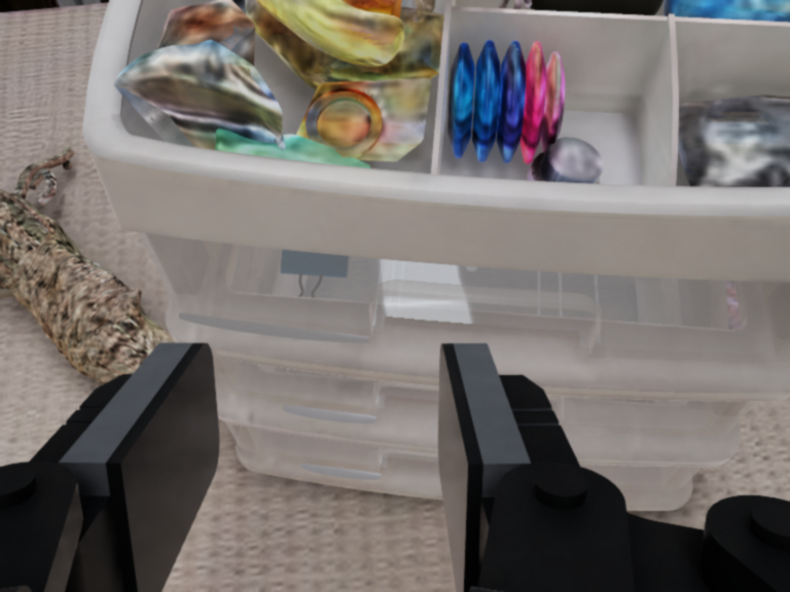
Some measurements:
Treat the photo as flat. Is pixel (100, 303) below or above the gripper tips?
above
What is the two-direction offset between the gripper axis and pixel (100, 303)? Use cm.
left 13.4 cm, down 6.8 cm
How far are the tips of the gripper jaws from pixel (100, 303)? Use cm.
29.0 cm
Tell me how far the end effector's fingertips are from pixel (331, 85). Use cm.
12.2 cm
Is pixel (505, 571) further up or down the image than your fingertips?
down
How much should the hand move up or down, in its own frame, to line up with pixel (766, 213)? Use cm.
up 1.5 cm
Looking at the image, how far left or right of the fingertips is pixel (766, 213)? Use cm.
right 9.8 cm
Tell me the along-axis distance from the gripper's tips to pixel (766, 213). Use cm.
7.3 cm
